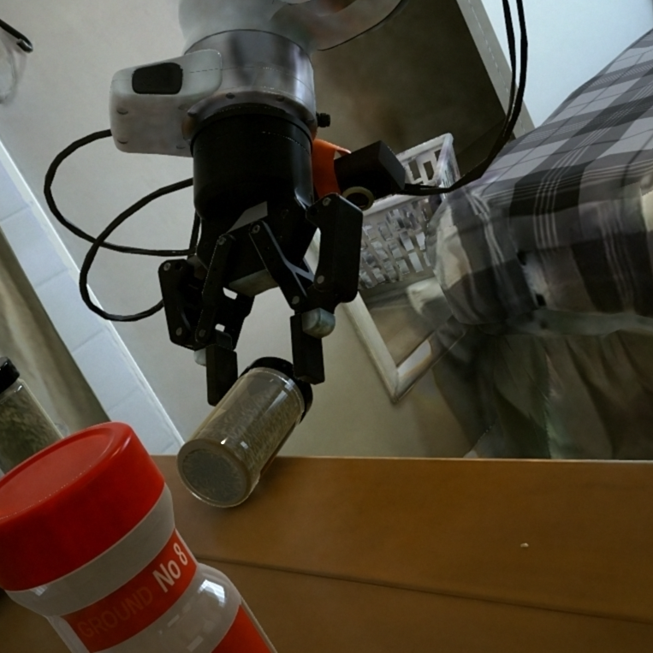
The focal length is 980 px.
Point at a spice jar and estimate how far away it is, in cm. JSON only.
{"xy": [245, 454], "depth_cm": 50.6}
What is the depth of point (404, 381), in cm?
204.5
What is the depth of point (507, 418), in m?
2.134
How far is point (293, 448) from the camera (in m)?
1.845
